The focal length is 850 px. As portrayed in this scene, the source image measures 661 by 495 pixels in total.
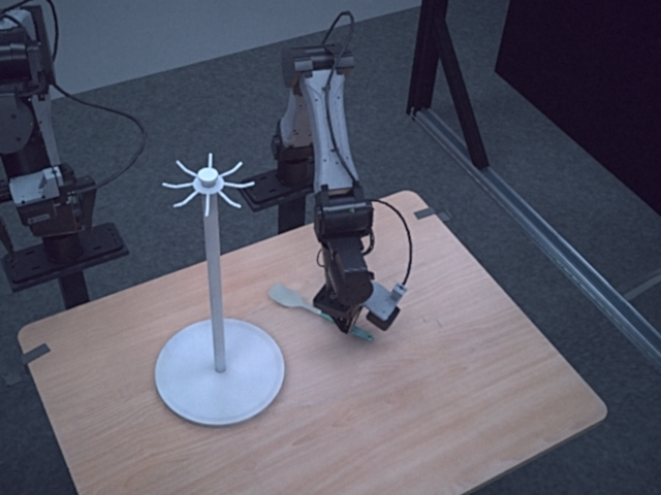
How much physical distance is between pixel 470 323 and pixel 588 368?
0.835 m

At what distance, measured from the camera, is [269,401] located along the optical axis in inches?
52.68

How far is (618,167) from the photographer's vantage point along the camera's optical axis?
8.847 feet

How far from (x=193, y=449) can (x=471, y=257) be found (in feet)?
2.071

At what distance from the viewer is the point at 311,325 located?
1.463m

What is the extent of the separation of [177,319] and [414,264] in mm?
443

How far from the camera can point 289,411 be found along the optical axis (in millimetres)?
1342

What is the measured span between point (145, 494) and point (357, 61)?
2.172 m

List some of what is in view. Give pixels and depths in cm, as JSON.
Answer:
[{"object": "white hook stand", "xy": [222, 376], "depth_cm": 136.6}, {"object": "teal spatula", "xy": [283, 292], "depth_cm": 150.4}]

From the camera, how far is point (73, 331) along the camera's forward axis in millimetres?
1426

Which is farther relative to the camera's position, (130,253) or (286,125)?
(130,253)

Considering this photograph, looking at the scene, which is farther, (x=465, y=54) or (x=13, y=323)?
(x=465, y=54)

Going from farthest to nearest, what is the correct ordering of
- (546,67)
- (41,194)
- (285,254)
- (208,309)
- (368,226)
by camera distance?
(546,67) → (285,254) → (208,309) → (368,226) → (41,194)

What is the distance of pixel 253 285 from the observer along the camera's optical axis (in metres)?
1.519

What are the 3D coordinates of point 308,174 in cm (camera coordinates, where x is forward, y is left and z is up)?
(168.4, 4.4, 14.4)

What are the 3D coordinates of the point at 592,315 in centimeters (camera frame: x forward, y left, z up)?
(231.4, -71.1, -18.4)

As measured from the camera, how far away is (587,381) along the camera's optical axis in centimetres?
215.9

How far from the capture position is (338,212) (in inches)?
49.74
